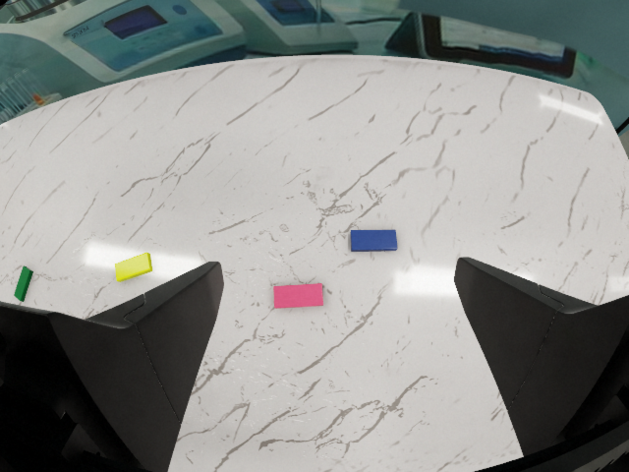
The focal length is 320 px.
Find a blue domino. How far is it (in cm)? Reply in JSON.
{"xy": [370, 239], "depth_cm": 29.1}
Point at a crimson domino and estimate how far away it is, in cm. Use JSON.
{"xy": [292, 293], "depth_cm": 27.5}
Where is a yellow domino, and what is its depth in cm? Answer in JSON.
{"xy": [126, 267], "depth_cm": 28.5}
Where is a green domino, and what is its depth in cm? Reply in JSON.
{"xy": [23, 291], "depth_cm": 27.6}
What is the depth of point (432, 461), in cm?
22.4
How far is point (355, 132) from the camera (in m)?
0.341
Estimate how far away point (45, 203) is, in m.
0.324
